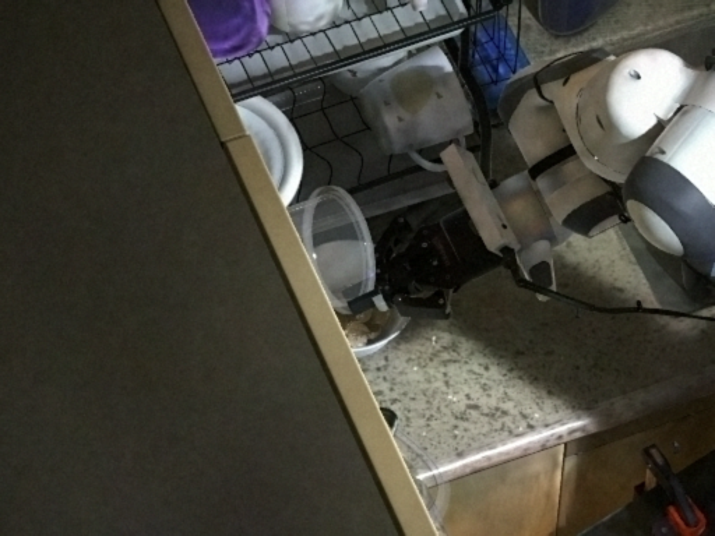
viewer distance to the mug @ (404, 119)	318 cm.
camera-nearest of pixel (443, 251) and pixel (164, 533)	Pixel (164, 533).
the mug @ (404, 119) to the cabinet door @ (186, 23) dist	150 cm.
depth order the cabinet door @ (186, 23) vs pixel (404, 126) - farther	Pixel (404, 126).
